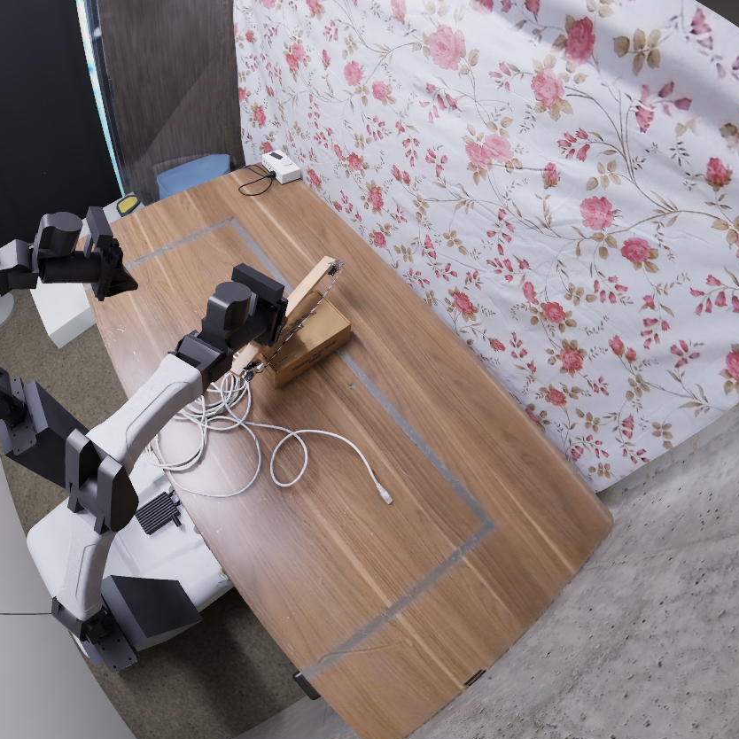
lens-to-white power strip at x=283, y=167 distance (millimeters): 1190
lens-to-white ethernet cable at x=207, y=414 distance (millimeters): 812
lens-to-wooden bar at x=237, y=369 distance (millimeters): 762
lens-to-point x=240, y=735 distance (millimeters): 1088
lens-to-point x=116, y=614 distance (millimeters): 606
